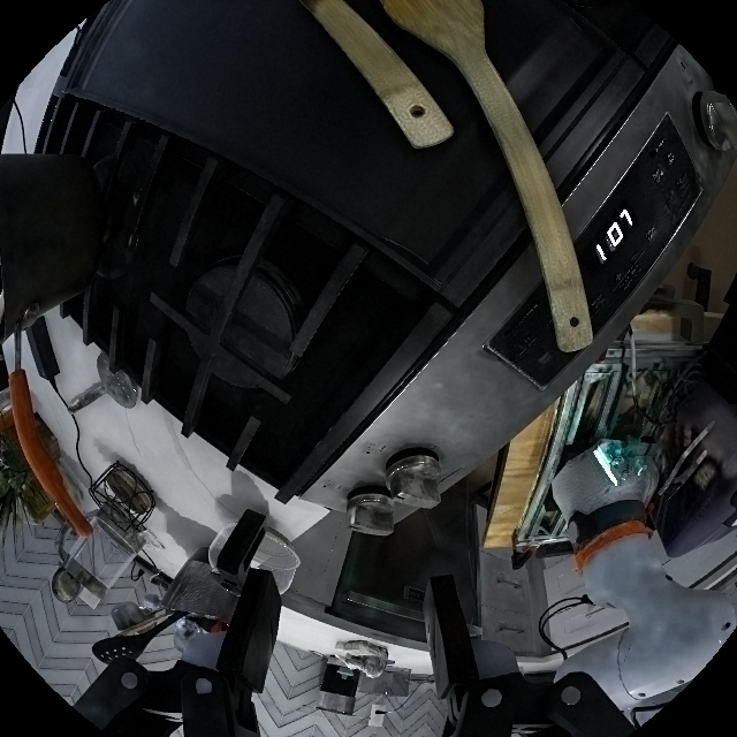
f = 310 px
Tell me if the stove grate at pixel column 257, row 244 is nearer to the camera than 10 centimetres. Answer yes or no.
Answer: no
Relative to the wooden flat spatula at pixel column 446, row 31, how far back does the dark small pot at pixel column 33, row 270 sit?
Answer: 2.8 centimetres
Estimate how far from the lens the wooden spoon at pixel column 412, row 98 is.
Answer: 12.2 centimetres
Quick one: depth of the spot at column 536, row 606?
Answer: 104.7 centimetres
